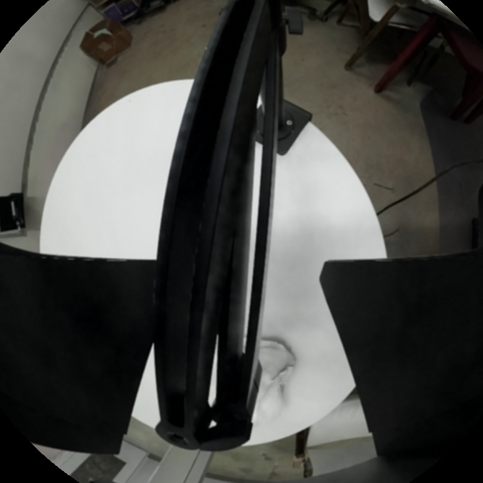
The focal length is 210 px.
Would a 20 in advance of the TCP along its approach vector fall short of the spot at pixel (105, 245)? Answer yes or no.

no

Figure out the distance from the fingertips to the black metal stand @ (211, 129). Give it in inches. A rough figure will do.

Around 2 in to the black metal stand @ (211, 129).

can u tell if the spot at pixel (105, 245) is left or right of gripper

Looks like left.

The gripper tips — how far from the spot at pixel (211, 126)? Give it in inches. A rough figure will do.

Around 2 in to the spot at pixel (211, 126).

